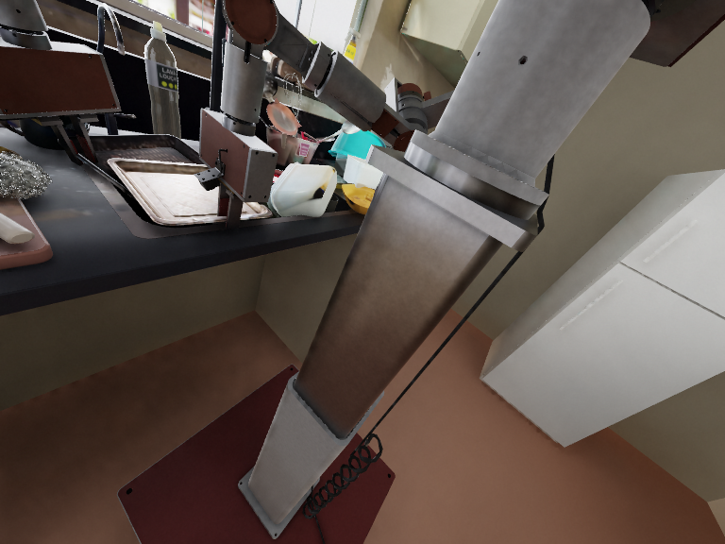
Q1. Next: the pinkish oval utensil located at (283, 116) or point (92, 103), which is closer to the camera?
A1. point (92, 103)

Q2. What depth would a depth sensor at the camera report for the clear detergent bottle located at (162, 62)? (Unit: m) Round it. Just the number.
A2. 0.58

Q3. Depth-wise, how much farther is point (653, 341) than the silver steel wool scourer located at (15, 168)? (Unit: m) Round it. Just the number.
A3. 0.91

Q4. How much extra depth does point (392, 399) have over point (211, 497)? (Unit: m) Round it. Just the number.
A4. 0.79

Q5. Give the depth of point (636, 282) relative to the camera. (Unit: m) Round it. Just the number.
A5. 1.21

